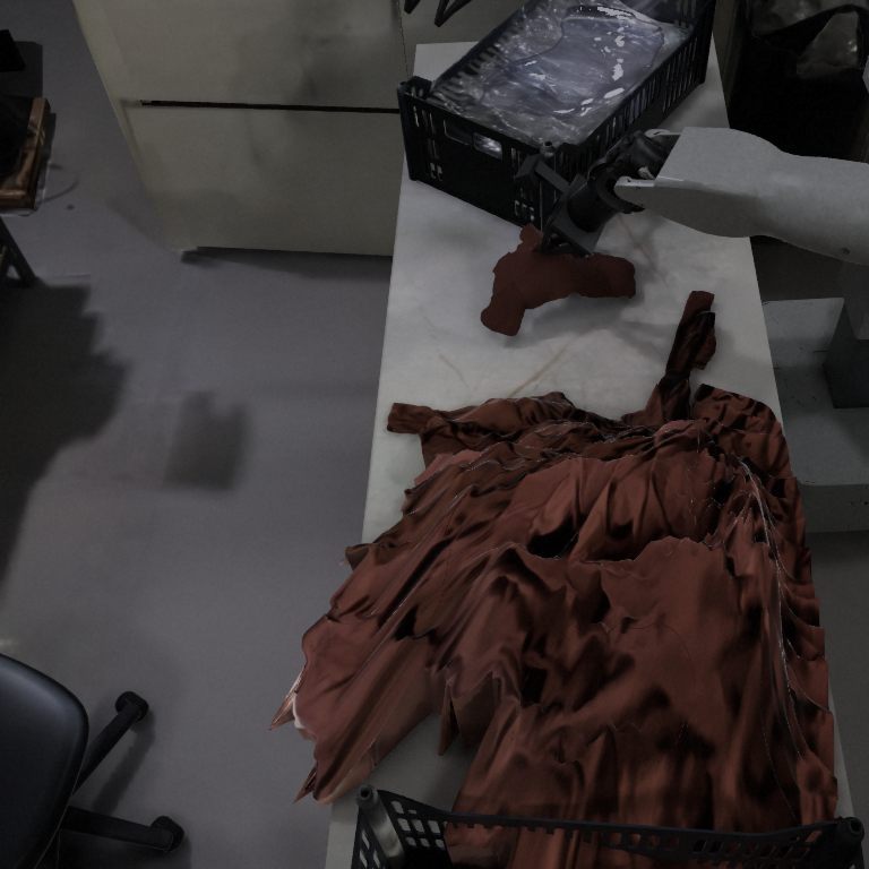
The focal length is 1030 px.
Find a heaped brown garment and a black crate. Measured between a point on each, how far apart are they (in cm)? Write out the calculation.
Heaped brown garment: pixel (484, 534), depth ≈ 110.9 cm
Black crate: pixel (824, 848), depth ≈ 88.7 cm
Offset across the image ≈ 37.7 cm
Depth offset = 110.9 − 88.7 = 22.2 cm
Straight-line distance = √(offset across the image² + depth offset²) = √(37.7² + 22.2²) = 43.8 cm
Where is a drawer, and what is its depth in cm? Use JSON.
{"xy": [304, 157], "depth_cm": 261.3}
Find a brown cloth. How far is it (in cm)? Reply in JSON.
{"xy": [524, 287], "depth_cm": 144.3}
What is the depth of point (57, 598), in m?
2.332
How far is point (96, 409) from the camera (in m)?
2.649
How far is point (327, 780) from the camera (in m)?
1.103
